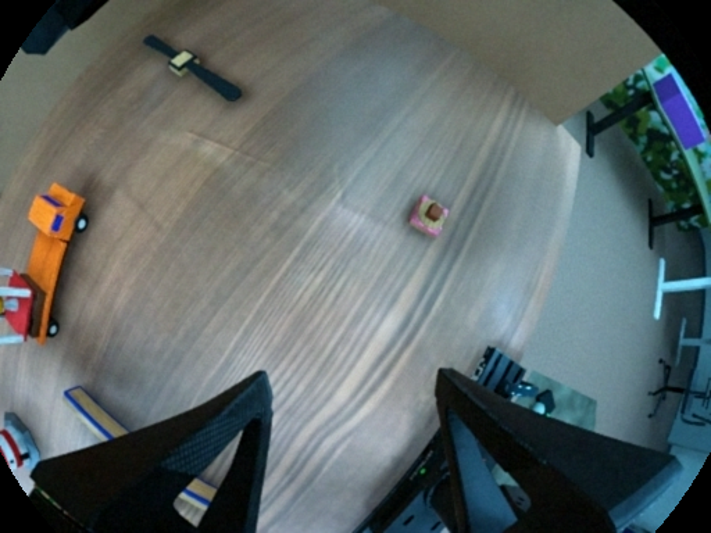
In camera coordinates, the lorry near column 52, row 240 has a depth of 0.17m.
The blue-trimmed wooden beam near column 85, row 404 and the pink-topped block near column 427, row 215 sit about 0.42m from each other.
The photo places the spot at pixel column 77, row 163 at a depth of 0.21m.
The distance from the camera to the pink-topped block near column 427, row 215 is 0.26m.
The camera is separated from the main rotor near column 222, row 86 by 0.24m.
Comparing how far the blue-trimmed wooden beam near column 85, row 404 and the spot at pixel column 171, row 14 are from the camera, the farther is the spot at pixel column 171, row 14.
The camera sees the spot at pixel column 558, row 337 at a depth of 1.16m.
